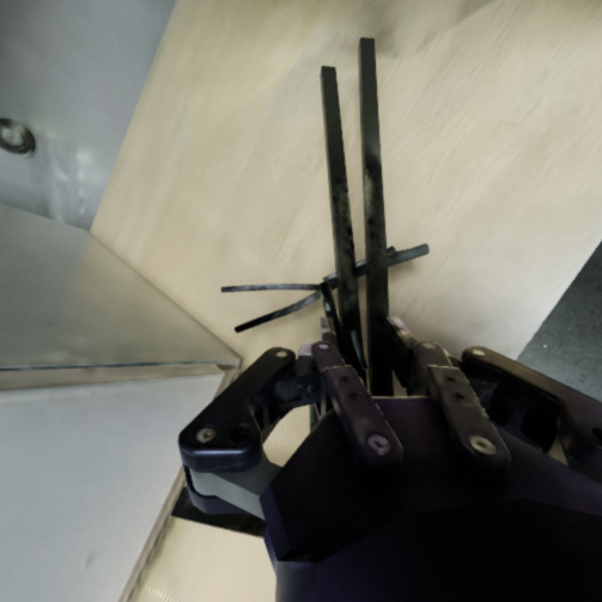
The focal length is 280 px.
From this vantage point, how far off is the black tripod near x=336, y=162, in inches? 7.9 in
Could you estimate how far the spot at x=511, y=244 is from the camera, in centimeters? 19.0 cm
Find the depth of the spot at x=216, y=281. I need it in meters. 0.327 m
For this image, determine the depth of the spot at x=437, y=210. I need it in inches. 8.6 in
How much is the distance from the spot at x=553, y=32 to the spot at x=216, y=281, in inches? 13.2 in
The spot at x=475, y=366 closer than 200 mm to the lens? yes
